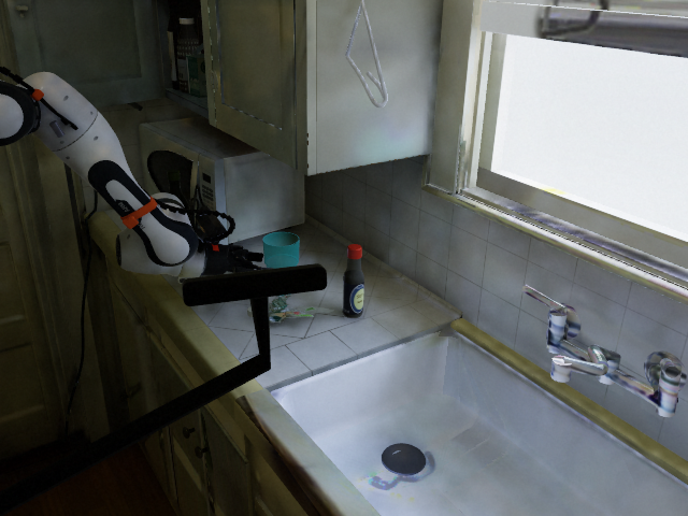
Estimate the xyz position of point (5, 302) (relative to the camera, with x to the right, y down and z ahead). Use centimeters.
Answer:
(-106.7, 14.1, 201.7)

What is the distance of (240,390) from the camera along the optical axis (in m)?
1.189

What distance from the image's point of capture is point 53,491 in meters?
2.089

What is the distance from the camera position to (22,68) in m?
1.595

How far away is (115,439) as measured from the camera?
713 mm

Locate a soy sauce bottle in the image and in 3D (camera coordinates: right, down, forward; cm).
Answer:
(356, 305), at (2.7, 10.6, 142.1)

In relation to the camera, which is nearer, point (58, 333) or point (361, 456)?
point (361, 456)

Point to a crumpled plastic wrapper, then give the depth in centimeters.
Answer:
(281, 315), 142.2 centimeters

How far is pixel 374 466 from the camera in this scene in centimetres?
125.5

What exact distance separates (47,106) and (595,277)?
38.46 inches

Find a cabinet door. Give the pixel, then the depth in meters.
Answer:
(255,36), 1.326 meters

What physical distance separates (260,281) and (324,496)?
391 mm

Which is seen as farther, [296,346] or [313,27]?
[296,346]

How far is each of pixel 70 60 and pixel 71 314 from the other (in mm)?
808

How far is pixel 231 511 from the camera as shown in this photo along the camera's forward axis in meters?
1.434

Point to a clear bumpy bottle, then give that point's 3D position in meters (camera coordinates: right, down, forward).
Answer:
(187, 46), at (-0.445, -0.601, 1.818)

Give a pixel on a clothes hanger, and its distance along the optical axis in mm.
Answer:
(370, 76), 1151 mm

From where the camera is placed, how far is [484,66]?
50.48 inches

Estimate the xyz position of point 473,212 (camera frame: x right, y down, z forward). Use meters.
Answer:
(0.272, -0.096, 1.343)

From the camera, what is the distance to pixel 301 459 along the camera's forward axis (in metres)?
1.031

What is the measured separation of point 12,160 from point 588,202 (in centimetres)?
153.1

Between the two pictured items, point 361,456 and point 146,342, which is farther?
point 146,342
